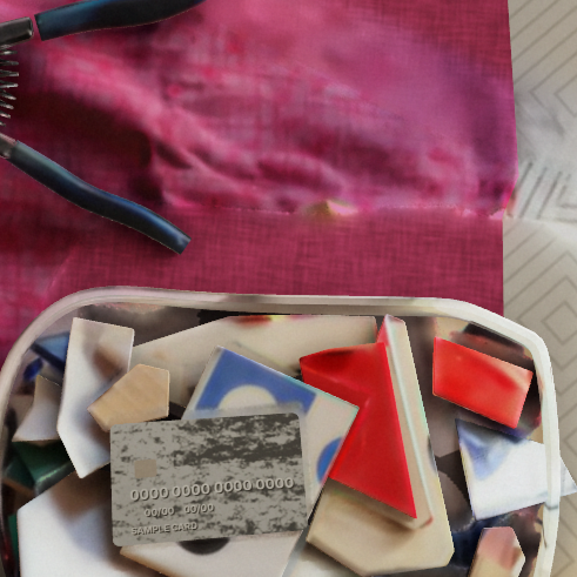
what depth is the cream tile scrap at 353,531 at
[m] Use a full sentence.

The cream tile scrap at 353,531 is at a depth of 0.814 meters.

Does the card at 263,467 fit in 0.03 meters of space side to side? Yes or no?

No.

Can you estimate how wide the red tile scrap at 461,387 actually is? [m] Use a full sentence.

A gripper closing on the red tile scrap at 461,387 needs an opening of about 0.026 meters.

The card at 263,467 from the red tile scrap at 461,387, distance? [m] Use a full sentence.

The card at 263,467 and the red tile scrap at 461,387 sit about 0.099 meters from each other.

